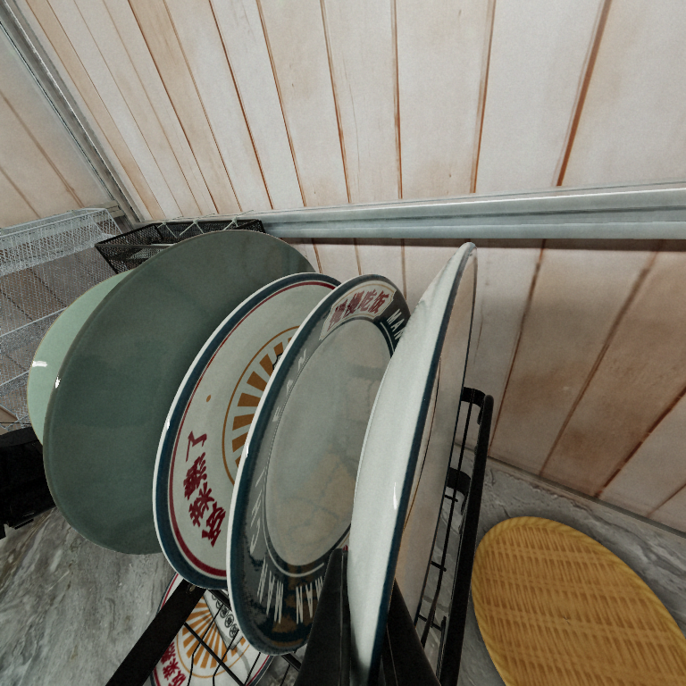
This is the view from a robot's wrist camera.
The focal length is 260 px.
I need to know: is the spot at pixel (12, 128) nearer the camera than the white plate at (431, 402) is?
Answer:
No.
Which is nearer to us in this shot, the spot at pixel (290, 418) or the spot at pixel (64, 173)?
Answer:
The spot at pixel (290, 418) is the nearer one.
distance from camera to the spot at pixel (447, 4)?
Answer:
I'd estimate 19.6 cm.
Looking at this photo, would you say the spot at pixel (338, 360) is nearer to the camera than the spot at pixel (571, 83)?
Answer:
Yes.
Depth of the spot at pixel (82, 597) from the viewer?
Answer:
About 37.8 cm from the camera.
